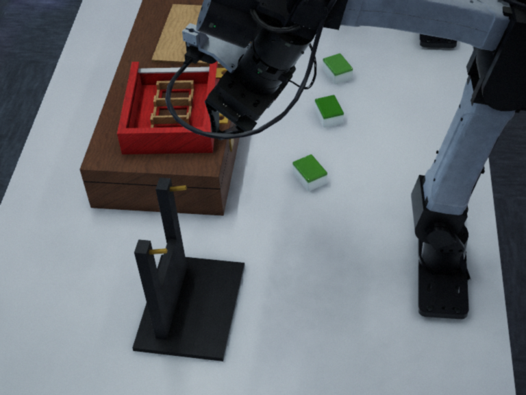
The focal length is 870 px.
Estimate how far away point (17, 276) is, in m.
1.331
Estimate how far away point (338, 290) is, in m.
1.282
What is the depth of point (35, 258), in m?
1.352
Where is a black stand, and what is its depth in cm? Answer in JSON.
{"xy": [183, 323], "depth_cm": 124.5}
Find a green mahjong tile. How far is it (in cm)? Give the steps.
Location: (339, 72)
Opposite edges: (333, 55), (342, 82)
Size in the image = sqrt((342 - 333)^2 + (82 - 55)^2) = 28 px
Physical size: about 5.5 cm
Depth = focal length * physical size / size in the image = 870 * 5.5 / 28 = 170.9 cm
